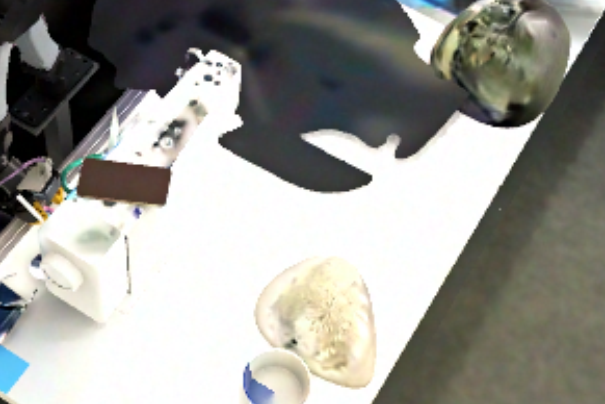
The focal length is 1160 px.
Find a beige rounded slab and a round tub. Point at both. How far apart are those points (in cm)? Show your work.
Beige rounded slab: at (325, 323), depth: about 209.5 cm
Round tub: at (275, 386), depth: about 206.0 cm
Difference across the image: about 13.8 cm
Depth difference = 209.5 - 206.0 = 3.5 cm
Distance = sqrt(difference across the image^2 + depth difference^2) = sqrt(13.8^2 + 3.5^2) = 14.2 cm
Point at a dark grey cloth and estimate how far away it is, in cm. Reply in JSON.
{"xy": [333, 17], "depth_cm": 247.8}
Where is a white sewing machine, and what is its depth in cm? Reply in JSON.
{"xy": [136, 236], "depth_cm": 201.8}
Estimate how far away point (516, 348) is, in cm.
293.3
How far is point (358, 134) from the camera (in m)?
2.36
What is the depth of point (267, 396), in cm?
204.9
